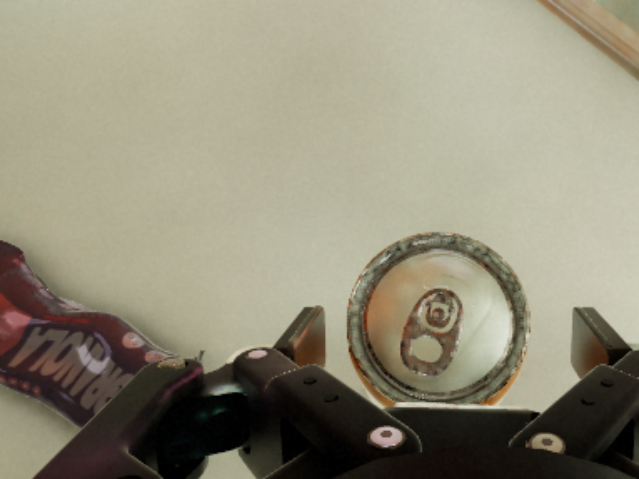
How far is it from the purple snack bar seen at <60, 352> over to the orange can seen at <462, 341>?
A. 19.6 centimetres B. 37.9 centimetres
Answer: A.
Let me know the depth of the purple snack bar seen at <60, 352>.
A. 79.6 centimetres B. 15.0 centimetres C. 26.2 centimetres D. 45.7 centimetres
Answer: C.
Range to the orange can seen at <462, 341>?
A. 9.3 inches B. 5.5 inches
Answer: B.
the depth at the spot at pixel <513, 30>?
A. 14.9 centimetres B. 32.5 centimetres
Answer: B.
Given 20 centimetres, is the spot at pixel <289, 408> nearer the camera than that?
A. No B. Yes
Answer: B.
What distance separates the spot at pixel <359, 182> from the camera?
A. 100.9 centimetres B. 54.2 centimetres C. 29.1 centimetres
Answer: C.
